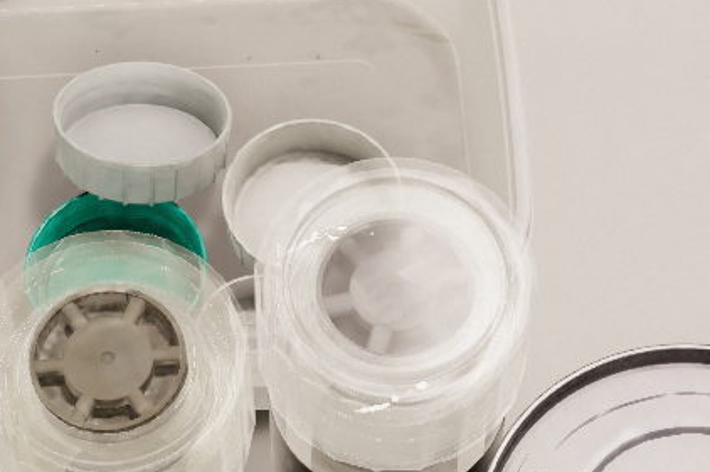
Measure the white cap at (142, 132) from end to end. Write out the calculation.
Physical size ≈ 3.9 cm
Endpoints: (54, 127), (228, 138)
Apparent size = sqrt((228 - 54)^2 + (138 - 127)^2) = 174 px
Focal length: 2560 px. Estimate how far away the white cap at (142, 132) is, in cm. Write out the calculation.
Distance from the camera = focal length * physical size / apparent size = 2560 * 3.9 / 174 = 57.4 cm
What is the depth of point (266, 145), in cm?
57.8
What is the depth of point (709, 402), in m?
0.444
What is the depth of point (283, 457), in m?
0.467
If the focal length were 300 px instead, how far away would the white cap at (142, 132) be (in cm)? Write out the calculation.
Distance from the camera = focal length * physical size / apparent size = 300 * 3.9 / 174 = 6.7 cm
